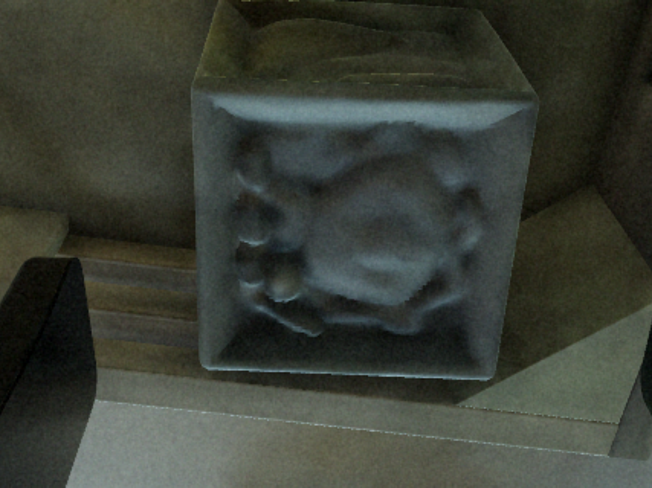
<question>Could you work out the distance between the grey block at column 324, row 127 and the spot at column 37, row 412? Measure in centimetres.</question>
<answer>6.9</answer>
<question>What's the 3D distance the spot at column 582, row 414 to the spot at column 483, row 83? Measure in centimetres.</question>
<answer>6.8</answer>
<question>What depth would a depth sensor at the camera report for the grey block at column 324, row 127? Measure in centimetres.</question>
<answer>14.3</answer>
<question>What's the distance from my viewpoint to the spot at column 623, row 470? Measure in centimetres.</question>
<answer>25.0</answer>
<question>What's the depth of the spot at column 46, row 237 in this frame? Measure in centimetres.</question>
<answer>19.3</answer>
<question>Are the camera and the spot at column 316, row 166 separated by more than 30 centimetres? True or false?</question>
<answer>false</answer>
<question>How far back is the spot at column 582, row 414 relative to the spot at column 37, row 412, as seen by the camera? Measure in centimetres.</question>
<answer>7.7</answer>
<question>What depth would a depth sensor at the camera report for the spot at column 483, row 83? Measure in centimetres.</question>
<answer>15.0</answer>
